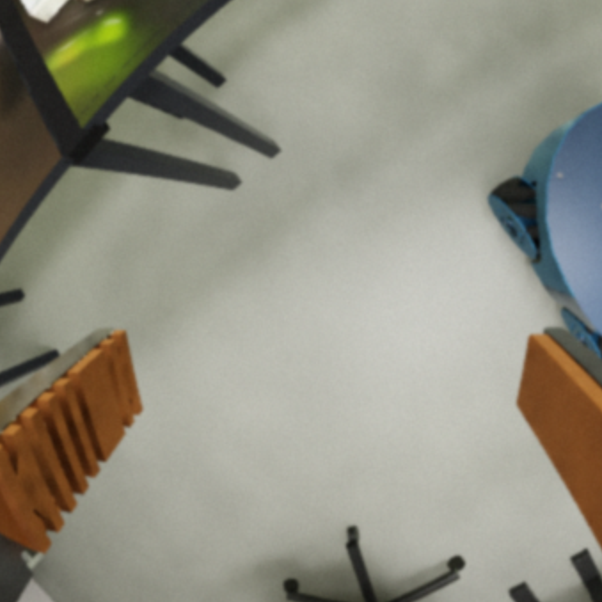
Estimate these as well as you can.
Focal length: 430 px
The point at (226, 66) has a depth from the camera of 107.3 cm.
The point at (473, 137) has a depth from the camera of 96.9 cm.
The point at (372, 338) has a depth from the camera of 111.6 cm.
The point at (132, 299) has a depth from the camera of 125.9 cm.
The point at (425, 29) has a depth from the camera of 94.1 cm.
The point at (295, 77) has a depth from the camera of 103.9 cm.
